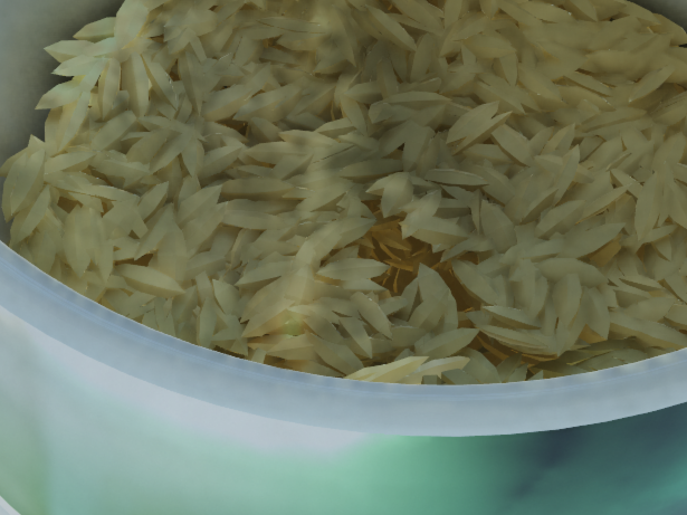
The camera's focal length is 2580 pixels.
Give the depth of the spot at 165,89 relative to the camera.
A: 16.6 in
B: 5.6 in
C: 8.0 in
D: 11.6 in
D: 11.6 in
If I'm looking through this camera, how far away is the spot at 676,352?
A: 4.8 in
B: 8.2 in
B: 8.2 in
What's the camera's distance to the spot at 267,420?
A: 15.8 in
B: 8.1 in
B: 8.1 in
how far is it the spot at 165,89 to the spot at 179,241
0.8 in.
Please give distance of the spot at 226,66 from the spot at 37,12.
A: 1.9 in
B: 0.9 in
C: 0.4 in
B: 0.9 in
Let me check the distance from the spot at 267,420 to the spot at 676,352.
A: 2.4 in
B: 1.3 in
B: 1.3 in
